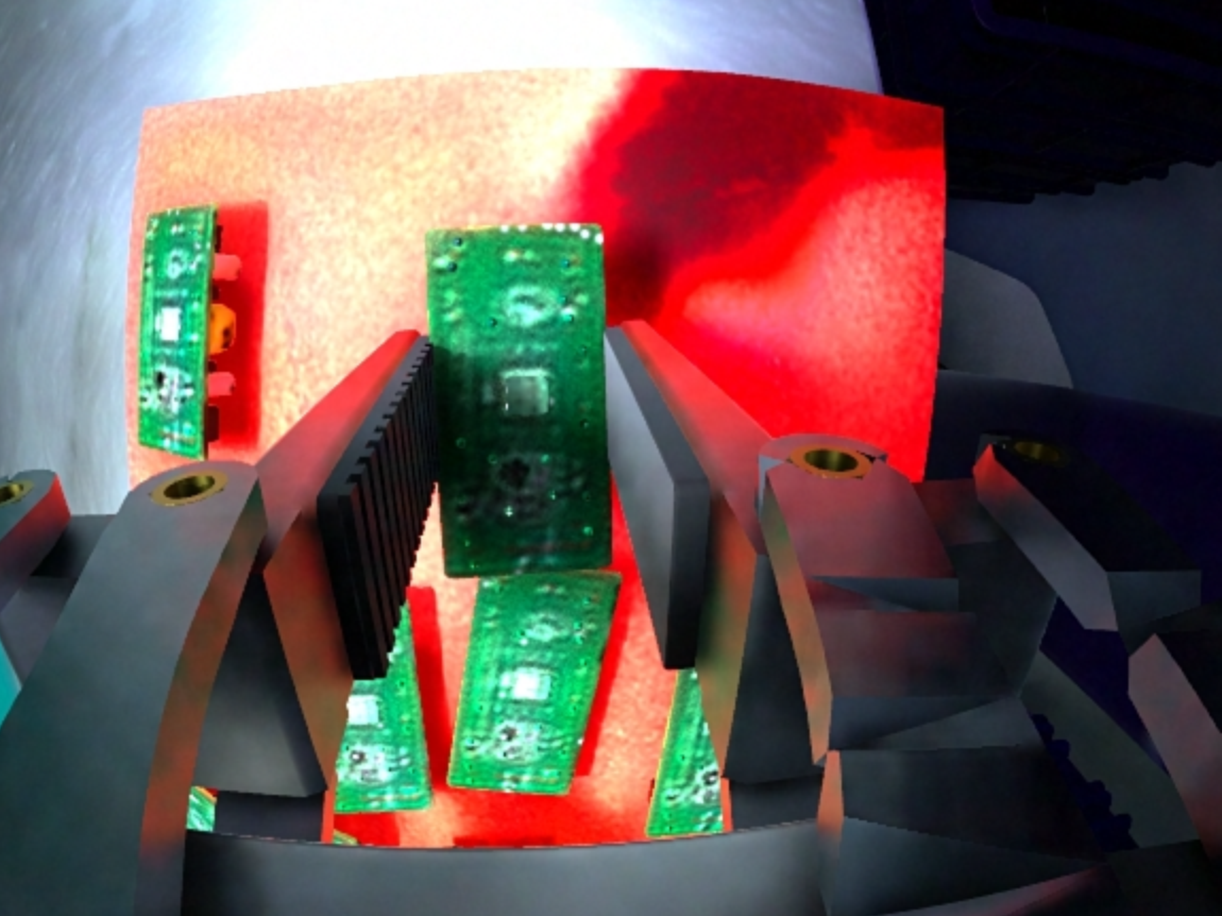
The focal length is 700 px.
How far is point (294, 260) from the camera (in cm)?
14.9
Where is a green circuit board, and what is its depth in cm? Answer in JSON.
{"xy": [513, 464], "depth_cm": 11.3}
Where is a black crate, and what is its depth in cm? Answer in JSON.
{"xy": [936, 20], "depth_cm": 31.9}
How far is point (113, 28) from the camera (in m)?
0.148
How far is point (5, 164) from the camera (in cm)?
16.2
